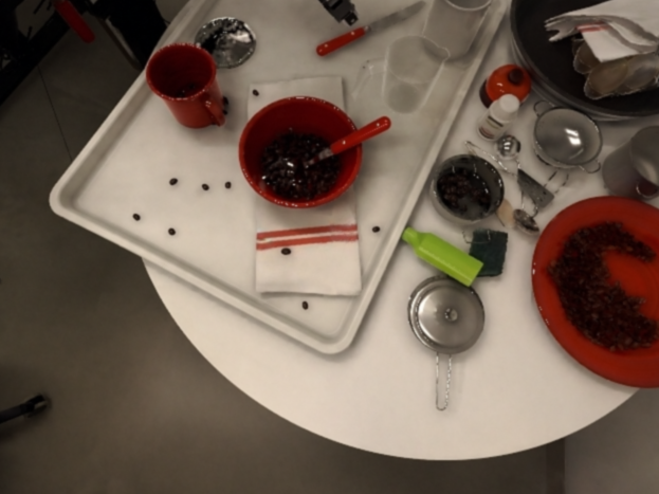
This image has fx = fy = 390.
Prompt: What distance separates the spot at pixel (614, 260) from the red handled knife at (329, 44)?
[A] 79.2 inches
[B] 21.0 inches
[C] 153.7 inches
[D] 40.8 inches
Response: [B] 21.0 inches

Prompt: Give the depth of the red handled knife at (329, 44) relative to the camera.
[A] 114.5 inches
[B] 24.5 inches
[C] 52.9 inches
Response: [B] 24.5 inches

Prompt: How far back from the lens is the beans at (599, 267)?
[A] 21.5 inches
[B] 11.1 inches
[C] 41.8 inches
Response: [A] 21.5 inches

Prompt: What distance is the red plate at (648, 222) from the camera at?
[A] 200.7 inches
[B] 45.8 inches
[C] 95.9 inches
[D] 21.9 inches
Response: [D] 21.9 inches

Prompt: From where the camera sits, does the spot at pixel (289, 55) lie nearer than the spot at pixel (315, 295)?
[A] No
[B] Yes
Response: [A] No

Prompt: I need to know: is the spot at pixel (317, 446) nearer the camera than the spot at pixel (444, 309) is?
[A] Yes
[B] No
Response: [B] No

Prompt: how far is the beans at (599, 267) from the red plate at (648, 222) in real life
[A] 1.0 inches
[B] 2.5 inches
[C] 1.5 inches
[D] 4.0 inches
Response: [D] 4.0 inches

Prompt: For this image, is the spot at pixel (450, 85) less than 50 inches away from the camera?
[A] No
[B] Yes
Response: [B] Yes

